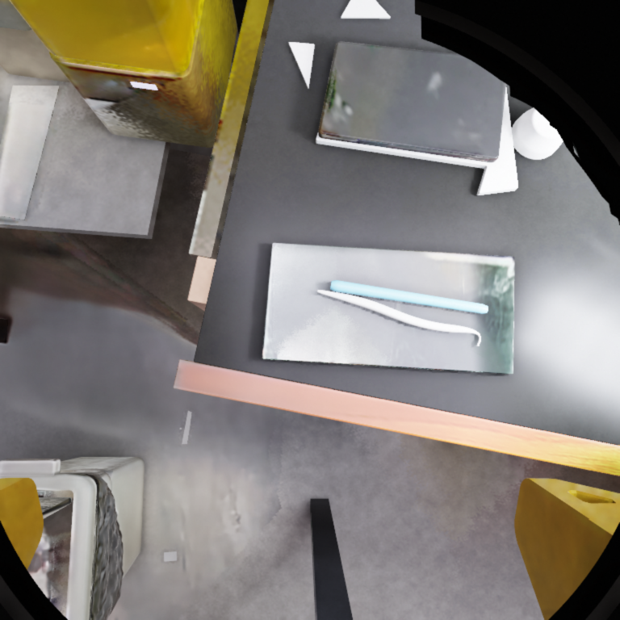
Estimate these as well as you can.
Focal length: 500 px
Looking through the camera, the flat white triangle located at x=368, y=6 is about 17.0 in away.
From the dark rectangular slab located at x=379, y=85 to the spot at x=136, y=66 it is 9.5 in.
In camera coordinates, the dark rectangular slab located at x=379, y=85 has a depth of 16.0 in.
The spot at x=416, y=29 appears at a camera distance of 17.0 in.
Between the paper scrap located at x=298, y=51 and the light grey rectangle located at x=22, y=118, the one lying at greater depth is the light grey rectangle.
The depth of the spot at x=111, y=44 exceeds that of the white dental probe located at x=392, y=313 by 2.5 in.
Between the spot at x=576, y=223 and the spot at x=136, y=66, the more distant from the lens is the spot at x=136, y=66.
